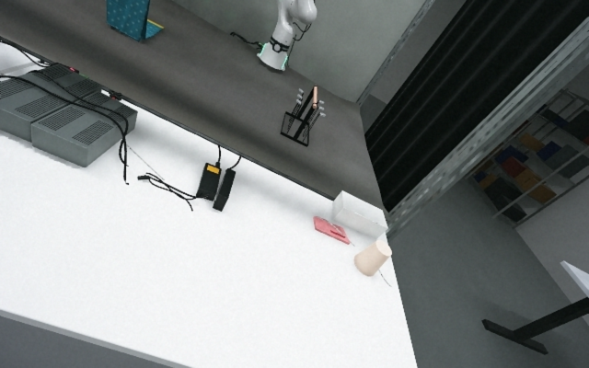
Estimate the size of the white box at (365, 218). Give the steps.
Physical span: about 20.1 cm
Edges: (332, 202), (387, 229)
Apparent span = sqrt((387 - 332)^2 + (229 - 202)^2) = 61 px
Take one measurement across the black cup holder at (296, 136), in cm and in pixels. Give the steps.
Physical span: about 21.1 cm
Edges: (290, 139), (316, 94)
Apparent span = sqrt((316 - 290)^2 + (139 - 94)^2) = 52 px
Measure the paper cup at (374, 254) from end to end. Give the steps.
Physical span: about 11.2 cm
Edges: (358, 270), (386, 243)
Apparent span = sqrt((386 - 358)^2 + (270 - 243)^2) = 39 px
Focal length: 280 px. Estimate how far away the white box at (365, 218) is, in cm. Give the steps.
Distance = focal length * physical span / apparent span = 280 * 20.1 / 61 = 92.3 cm
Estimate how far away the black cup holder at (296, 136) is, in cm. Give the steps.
Distance = focal length * physical span / apparent span = 280 * 21.1 / 52 = 113.6 cm
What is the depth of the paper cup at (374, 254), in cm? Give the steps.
Distance = focal length * physical span / apparent span = 280 * 11.2 / 39 = 80.4 cm
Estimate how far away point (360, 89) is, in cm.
199.2
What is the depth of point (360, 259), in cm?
82.2
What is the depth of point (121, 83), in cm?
90.6
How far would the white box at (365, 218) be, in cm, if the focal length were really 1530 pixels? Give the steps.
Distance = focal length * physical span / apparent span = 1530 * 20.1 / 61 = 504.1 cm
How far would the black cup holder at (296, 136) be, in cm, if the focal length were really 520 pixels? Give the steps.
Distance = focal length * physical span / apparent span = 520 * 21.1 / 52 = 211.0 cm
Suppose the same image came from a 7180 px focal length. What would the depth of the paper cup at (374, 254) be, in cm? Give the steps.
Distance = focal length * physical span / apparent span = 7180 * 11.2 / 39 = 2061.9 cm
